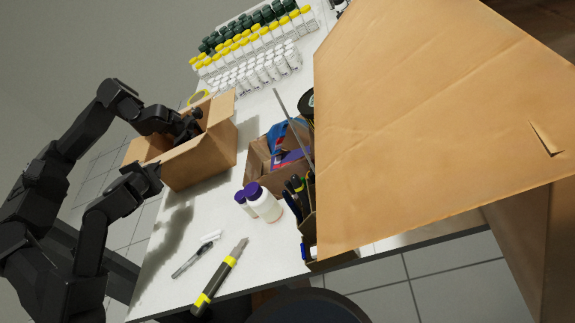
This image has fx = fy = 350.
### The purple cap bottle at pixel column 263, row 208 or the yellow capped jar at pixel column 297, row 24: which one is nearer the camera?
the purple cap bottle

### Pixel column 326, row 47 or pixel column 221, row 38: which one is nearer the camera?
pixel column 326, row 47

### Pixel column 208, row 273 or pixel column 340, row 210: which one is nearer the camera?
pixel column 340, row 210

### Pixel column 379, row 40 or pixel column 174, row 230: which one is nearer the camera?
pixel column 379, row 40

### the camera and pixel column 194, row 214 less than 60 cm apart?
no

